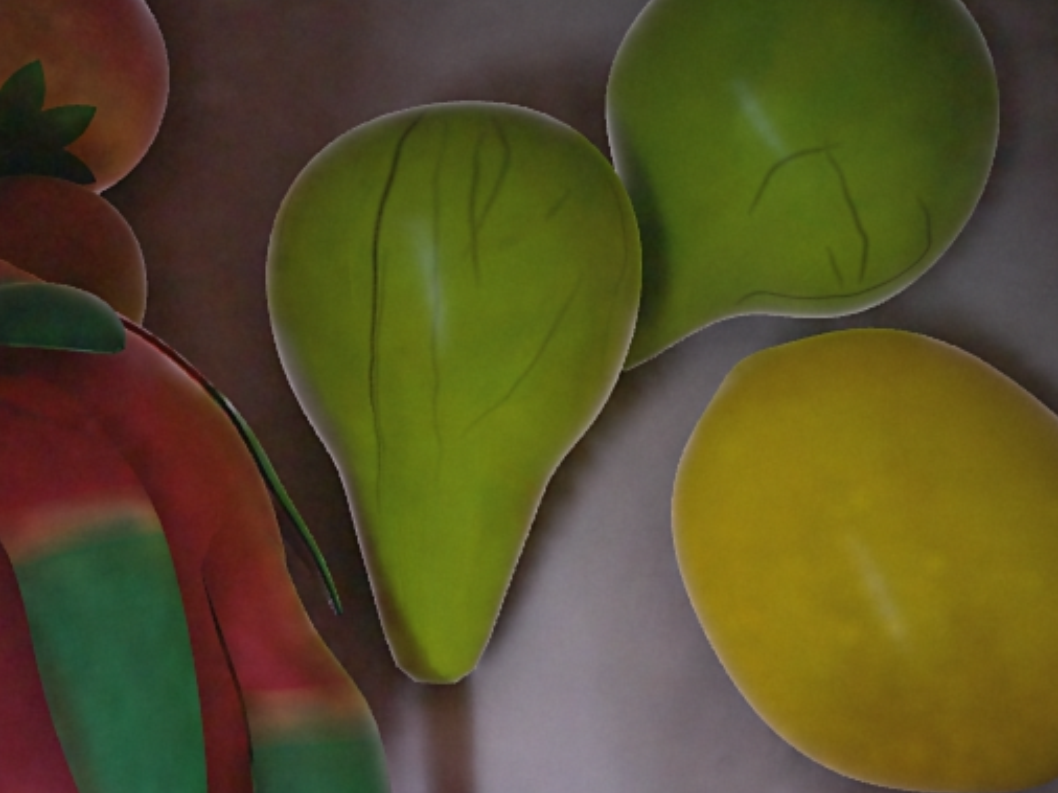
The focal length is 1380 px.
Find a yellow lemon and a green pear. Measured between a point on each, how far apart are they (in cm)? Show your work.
Yellow lemon: pixel (810, 547), depth ≈ 19.9 cm
Green pear: pixel (425, 319), depth ≈ 21.2 cm
Difference in the image plane ≈ 6.5 cm
Depth difference = 21.2 - 19.9 = 1.3 cm
Total distance = √(difference in the image plane² + depth difference²) = √(6.5² + 1.3²) = 6.6 cm
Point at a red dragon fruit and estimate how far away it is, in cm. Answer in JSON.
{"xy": [82, 601], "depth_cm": 17.2}
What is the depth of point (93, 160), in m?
0.261
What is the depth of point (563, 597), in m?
0.254
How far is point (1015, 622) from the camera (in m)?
0.190
